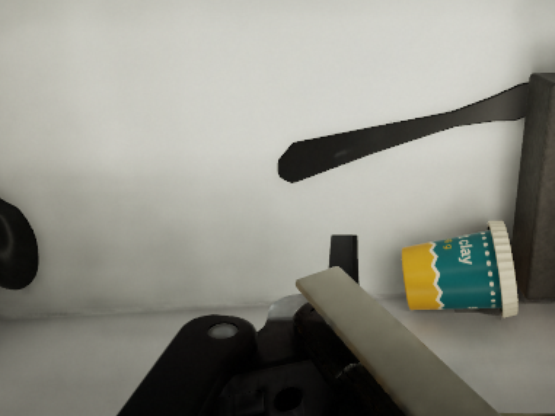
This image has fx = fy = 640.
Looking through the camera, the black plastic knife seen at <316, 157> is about 34 centimeters away.
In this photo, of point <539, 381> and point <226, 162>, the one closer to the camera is point <539, 381>.
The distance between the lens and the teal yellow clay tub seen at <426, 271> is 33 centimeters.
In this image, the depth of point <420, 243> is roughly 36 centimeters.
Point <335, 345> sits 11 centimeters from the camera.
